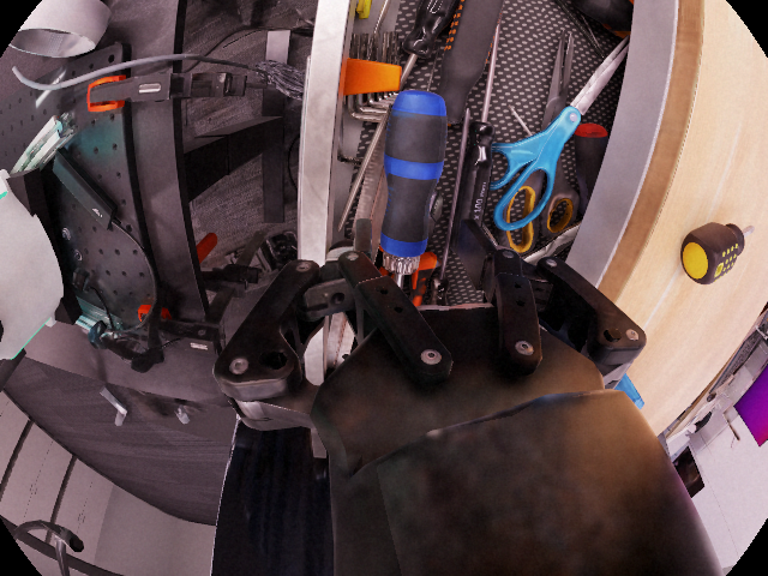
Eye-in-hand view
Operator: Is the black screwdriver at (x=442, y=15) beyond where the jaws end up after a 90 mm advance along their pointing direction? True or false?
Robot: False.
Operator: Is the orange hex key holder at (x=370, y=75) beyond where the jaws end up after a 30 mm advance along their pointing direction? True or false?
Robot: True.
Operator: Is the blue grey screwdriver at (x=427, y=141) beyond where the jaws end up after a 20 mm advance along their pointing direction? True or false?
Robot: True.
Operator: Is the long black screwdriver at (x=478, y=167) beyond where the jaws end up after a 80 mm advance along their pointing direction? True or false?
Robot: False.
Operator: Is the light blue scissors at (x=537, y=150) beyond where the jaws end up after a 100 mm advance along their pointing direction? True or false?
Robot: False.
